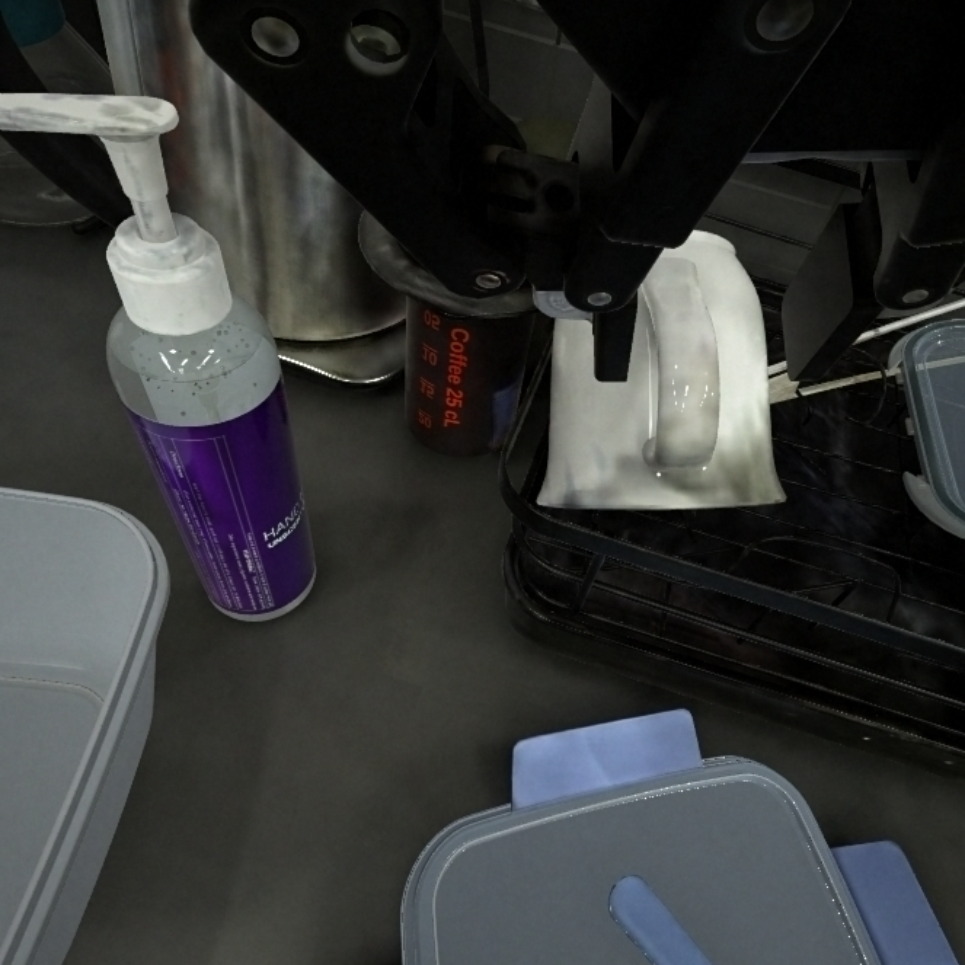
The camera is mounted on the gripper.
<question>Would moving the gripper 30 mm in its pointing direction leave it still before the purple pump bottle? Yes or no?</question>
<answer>No.</answer>
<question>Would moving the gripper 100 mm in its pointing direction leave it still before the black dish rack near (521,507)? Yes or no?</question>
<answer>No.</answer>
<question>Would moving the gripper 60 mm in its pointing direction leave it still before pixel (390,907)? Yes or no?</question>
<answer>Yes.</answer>
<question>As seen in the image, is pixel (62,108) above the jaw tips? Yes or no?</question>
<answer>Yes.</answer>
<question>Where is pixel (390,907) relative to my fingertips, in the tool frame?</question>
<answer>Left by 97 mm, down by 158 mm, forward by 131 mm.</answer>
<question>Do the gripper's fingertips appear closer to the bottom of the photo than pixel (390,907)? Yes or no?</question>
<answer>No.</answer>
